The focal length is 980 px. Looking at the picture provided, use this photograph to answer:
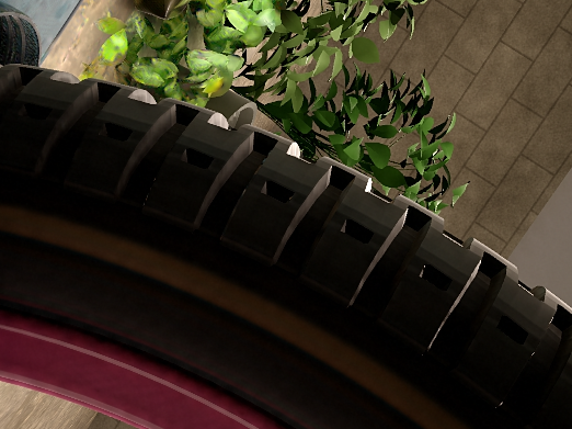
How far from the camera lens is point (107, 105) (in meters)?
0.157

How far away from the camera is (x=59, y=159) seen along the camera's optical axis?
152 mm

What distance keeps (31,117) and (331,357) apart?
0.059 meters

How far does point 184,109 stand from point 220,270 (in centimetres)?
3.2

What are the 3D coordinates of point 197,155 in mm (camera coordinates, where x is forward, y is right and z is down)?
(152, -14, -9)

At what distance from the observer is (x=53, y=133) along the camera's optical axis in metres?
0.152

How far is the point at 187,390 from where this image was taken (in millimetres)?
155

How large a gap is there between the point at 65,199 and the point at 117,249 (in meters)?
0.011

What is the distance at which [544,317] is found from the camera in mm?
149

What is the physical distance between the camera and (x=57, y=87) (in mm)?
160

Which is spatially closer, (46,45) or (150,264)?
(150,264)

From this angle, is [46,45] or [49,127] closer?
[49,127]

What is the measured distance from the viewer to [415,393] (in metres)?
0.142

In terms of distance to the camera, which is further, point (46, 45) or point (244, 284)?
point (46, 45)

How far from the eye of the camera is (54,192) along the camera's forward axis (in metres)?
0.149

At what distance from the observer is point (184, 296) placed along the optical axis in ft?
0.482

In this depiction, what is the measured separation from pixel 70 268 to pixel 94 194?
12 mm

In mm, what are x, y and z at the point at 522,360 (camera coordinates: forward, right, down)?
(143, 34, 21)

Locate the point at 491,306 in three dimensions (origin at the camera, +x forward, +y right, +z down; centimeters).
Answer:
(14.6, 3.1, 1.4)
